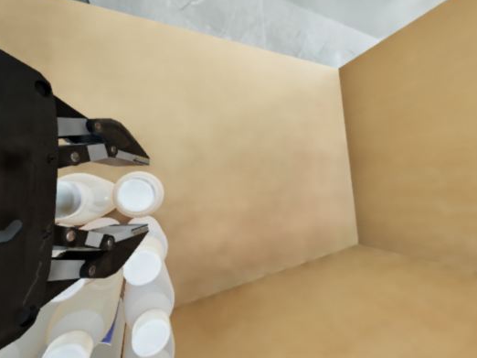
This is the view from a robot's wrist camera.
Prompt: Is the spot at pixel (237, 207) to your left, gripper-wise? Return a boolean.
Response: false

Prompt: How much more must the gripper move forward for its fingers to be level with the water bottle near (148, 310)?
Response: about 2.0 inches

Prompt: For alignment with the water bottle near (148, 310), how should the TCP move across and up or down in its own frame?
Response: 0.4 inches left, then 4.5 inches down

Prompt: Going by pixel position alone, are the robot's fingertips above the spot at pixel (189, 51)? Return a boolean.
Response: false

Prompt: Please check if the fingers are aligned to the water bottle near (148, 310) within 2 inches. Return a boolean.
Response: false

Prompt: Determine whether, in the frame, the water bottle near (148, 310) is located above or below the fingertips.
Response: below

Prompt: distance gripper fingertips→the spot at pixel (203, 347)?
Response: about 10.2 inches

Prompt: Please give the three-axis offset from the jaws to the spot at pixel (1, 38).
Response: 11.2 inches left, then 9.1 inches up, then 4.4 inches forward

